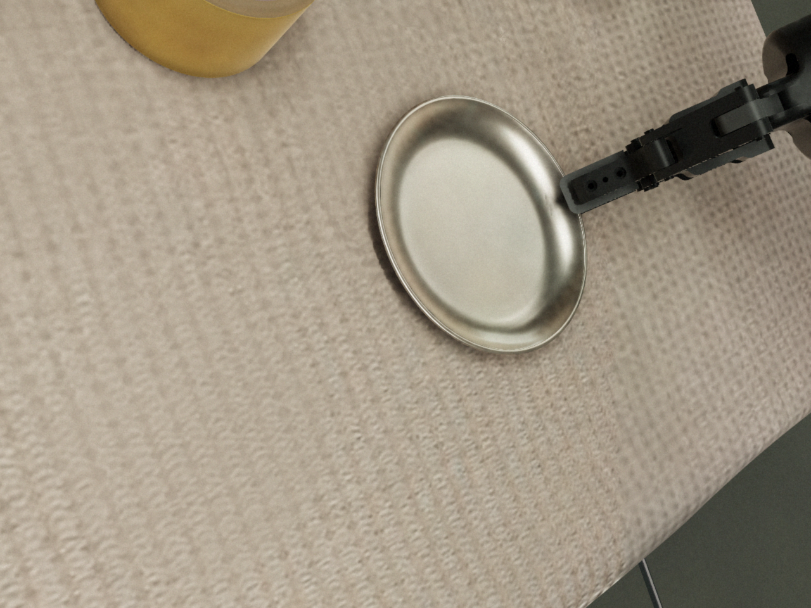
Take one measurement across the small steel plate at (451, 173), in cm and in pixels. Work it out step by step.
Actual size ≈ 13.9 cm
Opposite edges: (429, 98), (531, 351)
Size in pixels = √((531 − 429)² + (351 − 98)²) = 273 px
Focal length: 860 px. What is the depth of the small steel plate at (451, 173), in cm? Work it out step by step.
Distance from the camera = focal length × actual size ÷ size in pixels = 860 × 13.9 ÷ 273 = 43.8 cm
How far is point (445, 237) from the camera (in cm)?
43.5
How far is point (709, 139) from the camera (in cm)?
40.9
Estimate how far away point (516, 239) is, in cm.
46.3
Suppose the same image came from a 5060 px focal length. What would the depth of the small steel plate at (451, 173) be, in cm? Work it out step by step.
Distance from the camera = focal length × actual size ÷ size in pixels = 5060 × 13.9 ÷ 273 = 257.6 cm
